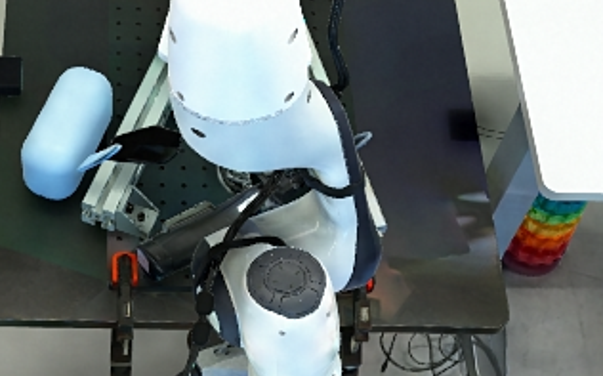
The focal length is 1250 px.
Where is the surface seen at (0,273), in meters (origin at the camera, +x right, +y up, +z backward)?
(-0.340, -0.097, -1.389)

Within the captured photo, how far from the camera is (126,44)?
62.31 inches

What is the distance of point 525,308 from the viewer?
2368mm

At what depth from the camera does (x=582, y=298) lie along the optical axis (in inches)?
94.38

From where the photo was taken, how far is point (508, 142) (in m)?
2.121

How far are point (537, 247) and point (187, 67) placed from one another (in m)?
1.505

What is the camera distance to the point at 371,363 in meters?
2.258

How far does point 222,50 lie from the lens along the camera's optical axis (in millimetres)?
907

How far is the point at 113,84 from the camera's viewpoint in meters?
1.544

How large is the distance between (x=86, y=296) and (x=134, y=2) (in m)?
0.433

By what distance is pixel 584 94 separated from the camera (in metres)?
1.727

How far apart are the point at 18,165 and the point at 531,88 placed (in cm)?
69.9

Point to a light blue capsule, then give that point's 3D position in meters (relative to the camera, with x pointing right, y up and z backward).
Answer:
[86,102], at (-0.247, 0.099, -1.426)

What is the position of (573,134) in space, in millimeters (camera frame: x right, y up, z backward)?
(356, 69, -1686)

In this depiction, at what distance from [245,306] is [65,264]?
1.296 feet
